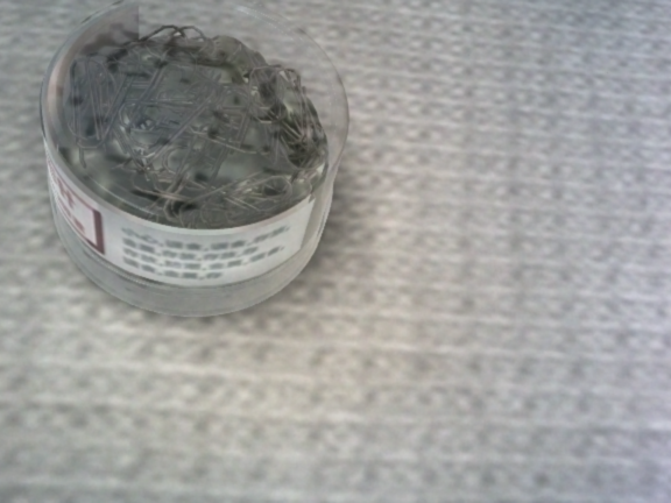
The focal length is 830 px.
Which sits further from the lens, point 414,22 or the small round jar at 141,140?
Point 414,22

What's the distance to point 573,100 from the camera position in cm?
About 22.9 centimetres

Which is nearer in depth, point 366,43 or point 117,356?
Point 117,356

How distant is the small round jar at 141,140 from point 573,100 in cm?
About 12.9 centimetres

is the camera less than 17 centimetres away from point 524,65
No

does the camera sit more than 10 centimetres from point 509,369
Yes

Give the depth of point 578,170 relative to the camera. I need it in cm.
About 21.6 centimetres

